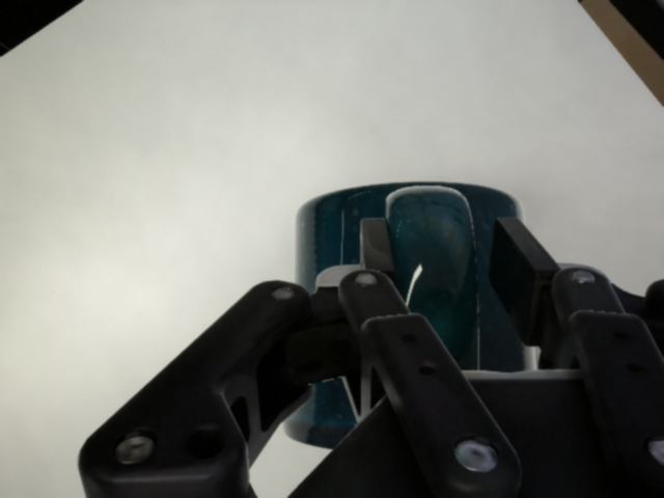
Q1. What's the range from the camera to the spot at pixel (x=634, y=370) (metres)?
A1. About 0.088 metres from the camera.

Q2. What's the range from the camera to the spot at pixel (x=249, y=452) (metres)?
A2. About 0.107 metres from the camera.

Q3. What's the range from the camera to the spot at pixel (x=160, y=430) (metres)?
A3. About 0.082 metres from the camera.

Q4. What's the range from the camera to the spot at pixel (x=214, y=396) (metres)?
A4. About 0.089 metres from the camera.

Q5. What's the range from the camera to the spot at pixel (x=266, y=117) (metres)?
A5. About 0.292 metres from the camera.

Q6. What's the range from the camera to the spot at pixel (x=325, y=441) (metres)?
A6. About 0.187 metres from the camera.

